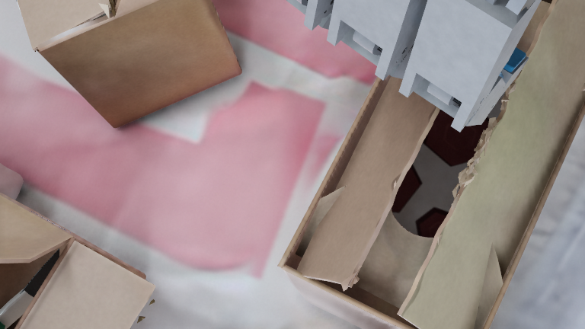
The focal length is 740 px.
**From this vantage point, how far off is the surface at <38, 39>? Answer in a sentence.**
The surface at <38, 39> sits about 448mm away.

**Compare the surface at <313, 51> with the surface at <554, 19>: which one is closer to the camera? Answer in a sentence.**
The surface at <554, 19> is nearer the lens.

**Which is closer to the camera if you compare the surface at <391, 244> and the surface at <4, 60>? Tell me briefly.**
The surface at <391, 244>.

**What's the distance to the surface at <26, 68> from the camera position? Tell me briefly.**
Roughly 606mm from the viewpoint.

